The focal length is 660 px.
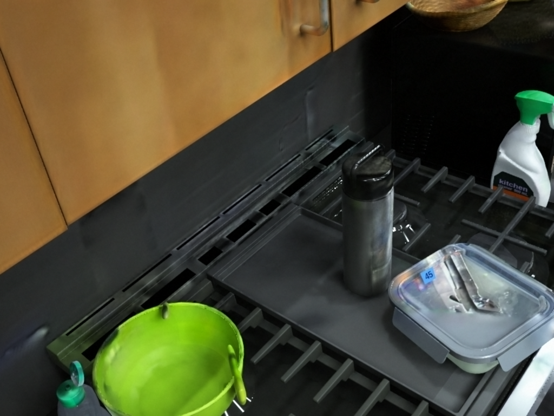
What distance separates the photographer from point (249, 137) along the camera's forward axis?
119.8cm

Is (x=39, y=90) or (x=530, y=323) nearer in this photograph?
(x=39, y=90)

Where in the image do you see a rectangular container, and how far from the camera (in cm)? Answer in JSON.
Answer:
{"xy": [516, 310], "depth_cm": 89.7}

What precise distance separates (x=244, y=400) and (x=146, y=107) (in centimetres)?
38.9

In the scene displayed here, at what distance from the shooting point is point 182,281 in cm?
107.4

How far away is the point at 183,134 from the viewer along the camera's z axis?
25.25 inches

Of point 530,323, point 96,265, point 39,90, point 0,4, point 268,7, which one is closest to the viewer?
point 0,4

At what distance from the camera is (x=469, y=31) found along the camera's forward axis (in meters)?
1.25

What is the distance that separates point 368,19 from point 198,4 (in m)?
0.30

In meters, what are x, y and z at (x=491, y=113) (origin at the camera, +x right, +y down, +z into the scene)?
(0.411, -0.181, 1.262)

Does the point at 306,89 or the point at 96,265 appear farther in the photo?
the point at 306,89

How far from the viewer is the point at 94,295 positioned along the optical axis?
1.03 meters

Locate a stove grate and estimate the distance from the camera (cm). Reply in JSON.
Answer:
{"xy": [340, 368], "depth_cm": 92.0}

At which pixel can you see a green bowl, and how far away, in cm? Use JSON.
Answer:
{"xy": [159, 369], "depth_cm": 94.4}

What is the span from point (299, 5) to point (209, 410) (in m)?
0.49

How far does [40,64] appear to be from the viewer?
0.50m

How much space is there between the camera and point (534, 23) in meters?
1.25

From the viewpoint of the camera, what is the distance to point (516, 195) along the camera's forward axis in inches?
48.38

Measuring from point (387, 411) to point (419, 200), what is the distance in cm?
49.6

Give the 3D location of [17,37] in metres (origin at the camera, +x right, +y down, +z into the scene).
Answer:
(-0.187, -0.123, 0.475)
